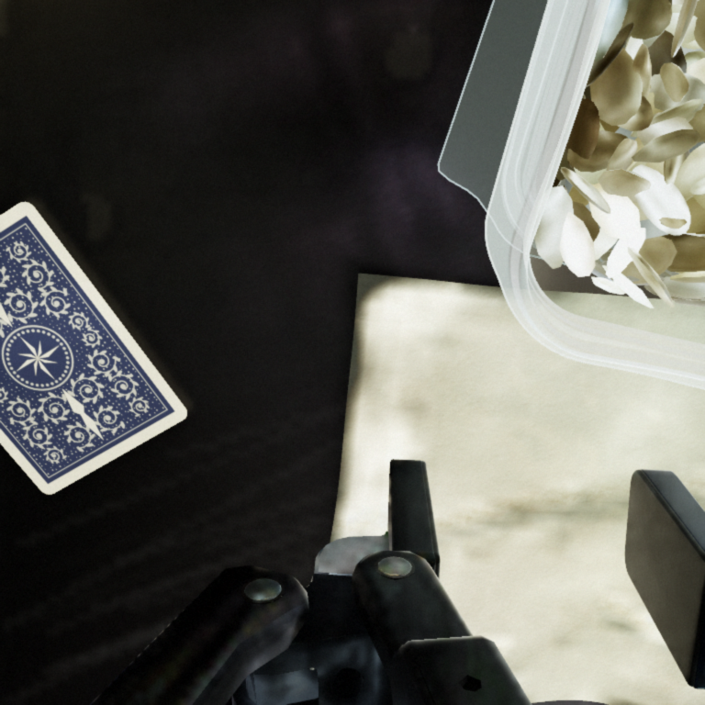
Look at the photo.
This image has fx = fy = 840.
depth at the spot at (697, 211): 0.23 m
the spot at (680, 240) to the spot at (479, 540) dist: 0.14 m
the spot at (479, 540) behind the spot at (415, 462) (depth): 0.15 m
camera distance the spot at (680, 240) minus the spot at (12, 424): -0.06 m
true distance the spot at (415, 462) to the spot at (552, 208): 0.09 m
